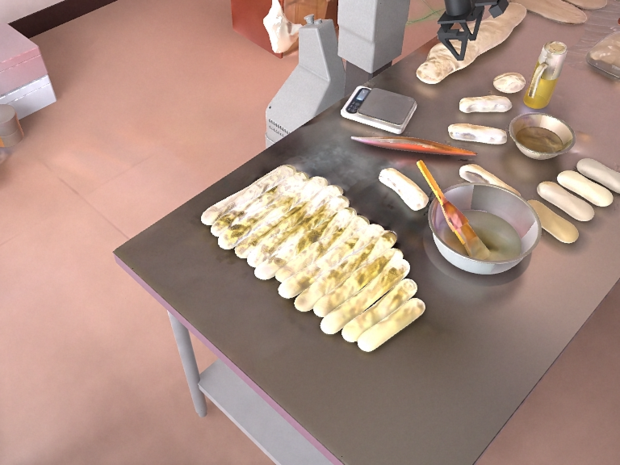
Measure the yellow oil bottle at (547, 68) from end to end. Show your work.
True size ≈ 17.9 cm
Endpoints: (533, 108), (558, 41)
Size in the image = sqrt((558 - 533)^2 + (108 - 41)^2) = 72 px
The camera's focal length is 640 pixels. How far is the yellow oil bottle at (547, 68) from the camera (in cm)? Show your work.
Distance from the camera = focal length * true size / size in the image = 640 * 17.9 / 72 = 159.1 cm
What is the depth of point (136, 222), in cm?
252.2
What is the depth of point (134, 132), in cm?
288.0
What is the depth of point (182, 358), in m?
1.710
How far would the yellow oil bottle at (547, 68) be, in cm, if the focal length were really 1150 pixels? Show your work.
Distance from the camera = focal length * true size / size in the image = 1150 * 17.9 / 72 = 285.9 cm
